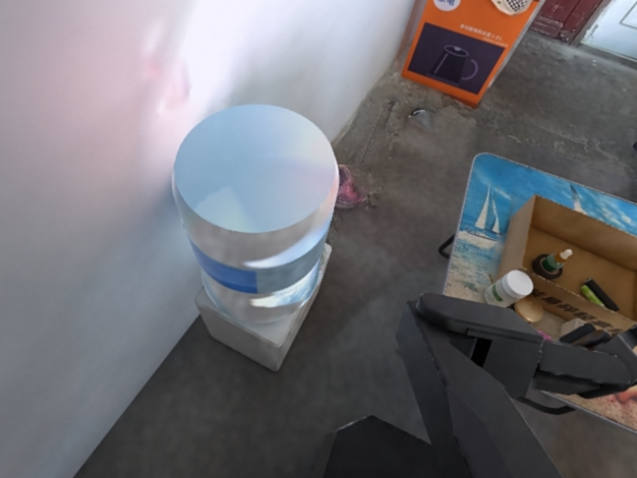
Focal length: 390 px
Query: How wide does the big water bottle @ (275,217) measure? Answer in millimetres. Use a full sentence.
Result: The width across the big water bottle @ (275,217) works out to 251 mm.
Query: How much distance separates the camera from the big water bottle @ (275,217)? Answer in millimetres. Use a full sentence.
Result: The distance between the camera and the big water bottle @ (275,217) comes out to 557 mm.
